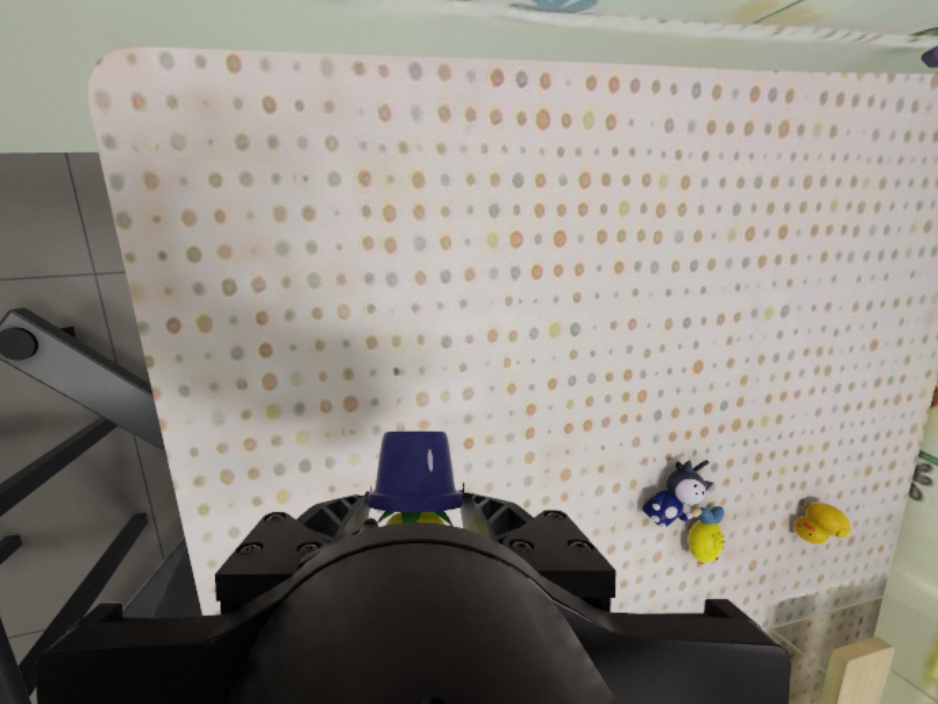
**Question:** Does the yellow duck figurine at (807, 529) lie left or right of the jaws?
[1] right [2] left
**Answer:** 1

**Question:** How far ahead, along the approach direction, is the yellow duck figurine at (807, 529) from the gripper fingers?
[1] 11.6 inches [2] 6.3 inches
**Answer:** 2

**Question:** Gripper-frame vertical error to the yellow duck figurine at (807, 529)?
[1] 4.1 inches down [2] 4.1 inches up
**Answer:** 1

